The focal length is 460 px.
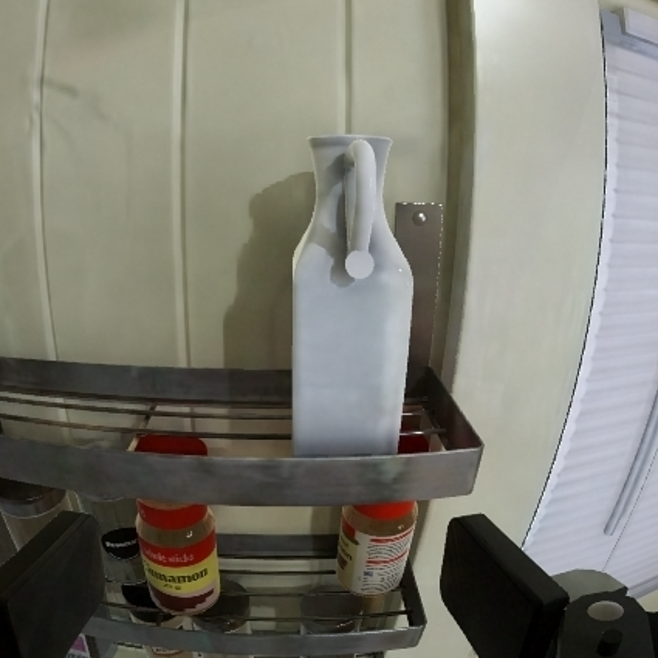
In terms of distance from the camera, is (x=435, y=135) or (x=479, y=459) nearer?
(x=479, y=459)

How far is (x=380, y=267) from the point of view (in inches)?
6.50

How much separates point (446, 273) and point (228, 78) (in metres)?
0.154

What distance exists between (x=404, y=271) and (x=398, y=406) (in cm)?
5.5

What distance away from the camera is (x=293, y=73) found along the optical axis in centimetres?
20.0

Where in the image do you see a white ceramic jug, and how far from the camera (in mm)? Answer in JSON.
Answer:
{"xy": [336, 387], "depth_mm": 178}

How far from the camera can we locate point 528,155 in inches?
8.16

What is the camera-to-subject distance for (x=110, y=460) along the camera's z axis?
16.5cm

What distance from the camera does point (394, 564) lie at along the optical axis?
0.819ft

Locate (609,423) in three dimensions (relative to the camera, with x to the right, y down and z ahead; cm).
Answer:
(29.4, 10.5, 41.1)

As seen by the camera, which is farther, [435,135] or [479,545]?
[435,135]

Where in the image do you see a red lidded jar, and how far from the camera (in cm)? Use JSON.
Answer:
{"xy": [175, 582], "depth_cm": 21.9}

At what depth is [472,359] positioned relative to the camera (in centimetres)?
24.1

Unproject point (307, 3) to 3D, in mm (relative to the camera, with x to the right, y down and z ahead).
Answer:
(-7, -163, 188)

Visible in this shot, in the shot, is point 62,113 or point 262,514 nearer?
point 62,113

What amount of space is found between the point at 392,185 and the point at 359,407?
115 mm

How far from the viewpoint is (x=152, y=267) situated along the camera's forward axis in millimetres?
226

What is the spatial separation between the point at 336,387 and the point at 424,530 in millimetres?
163

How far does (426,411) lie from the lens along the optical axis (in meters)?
0.243
